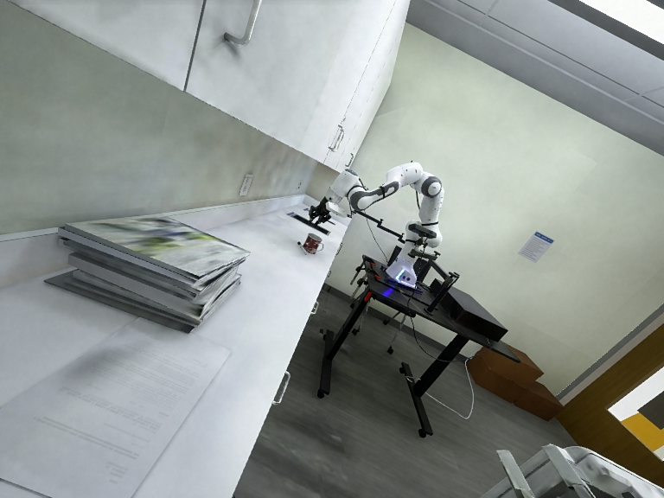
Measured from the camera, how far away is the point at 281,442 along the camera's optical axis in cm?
117.5

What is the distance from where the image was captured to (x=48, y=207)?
46.8 centimetres

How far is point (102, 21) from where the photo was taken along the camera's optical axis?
0.168 m

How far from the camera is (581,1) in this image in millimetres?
846

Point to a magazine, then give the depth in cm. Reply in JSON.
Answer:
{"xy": [155, 268], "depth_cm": 48.2}

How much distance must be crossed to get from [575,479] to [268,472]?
1.138m

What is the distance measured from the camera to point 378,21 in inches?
32.16

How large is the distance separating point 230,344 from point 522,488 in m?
0.749

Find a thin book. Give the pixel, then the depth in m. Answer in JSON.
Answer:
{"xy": [199, 257], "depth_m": 0.551}

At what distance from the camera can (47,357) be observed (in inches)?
14.71

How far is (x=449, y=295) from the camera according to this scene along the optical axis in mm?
1512

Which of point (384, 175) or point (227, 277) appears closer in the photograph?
point (227, 277)

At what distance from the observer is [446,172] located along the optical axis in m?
2.245

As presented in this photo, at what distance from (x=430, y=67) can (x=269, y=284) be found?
2.427m

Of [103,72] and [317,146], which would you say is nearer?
[103,72]

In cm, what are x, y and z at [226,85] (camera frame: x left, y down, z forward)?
(14.4, -22.5, 30.6)

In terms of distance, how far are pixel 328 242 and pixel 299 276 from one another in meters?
0.680

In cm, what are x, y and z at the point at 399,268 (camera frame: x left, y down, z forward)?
(-43.5, 12.5, 142.8)

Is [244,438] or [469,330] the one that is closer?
[244,438]
